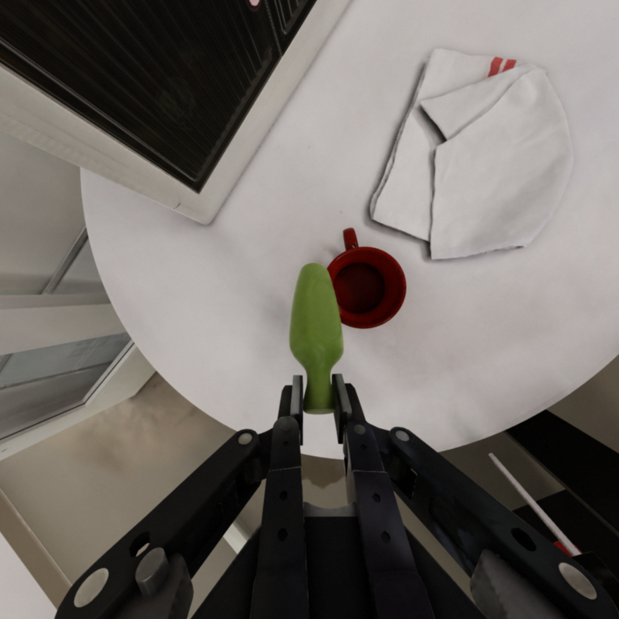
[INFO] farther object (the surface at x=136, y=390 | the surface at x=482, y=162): The surface at x=136, y=390
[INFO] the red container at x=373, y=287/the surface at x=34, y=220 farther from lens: The surface at x=34, y=220
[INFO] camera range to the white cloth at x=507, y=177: 23.5 centimeters
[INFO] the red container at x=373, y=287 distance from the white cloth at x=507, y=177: 19.6 centimeters
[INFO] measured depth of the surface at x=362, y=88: 27.5 centimeters
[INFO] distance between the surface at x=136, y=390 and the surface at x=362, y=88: 176.2 centimeters
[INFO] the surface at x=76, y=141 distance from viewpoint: 16.6 centimeters
